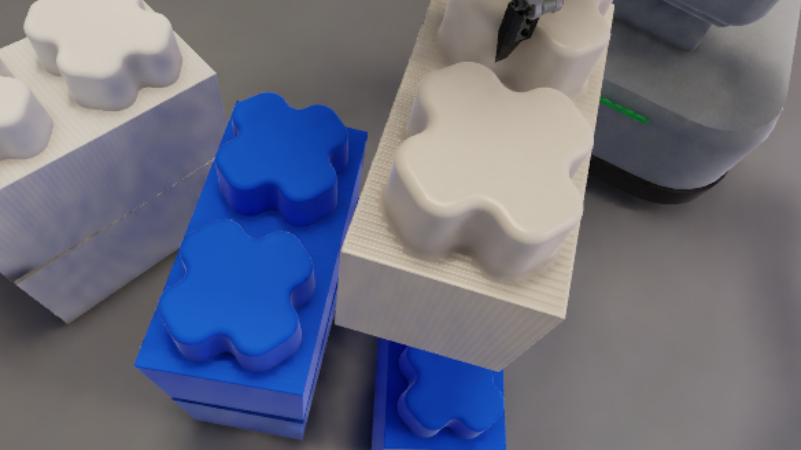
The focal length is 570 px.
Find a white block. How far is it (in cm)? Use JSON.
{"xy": [488, 259], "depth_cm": 35.5}
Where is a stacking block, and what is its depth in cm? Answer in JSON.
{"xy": [135, 132], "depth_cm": 61.9}
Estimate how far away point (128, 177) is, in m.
0.664
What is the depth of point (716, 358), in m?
0.978
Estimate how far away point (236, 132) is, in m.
0.574
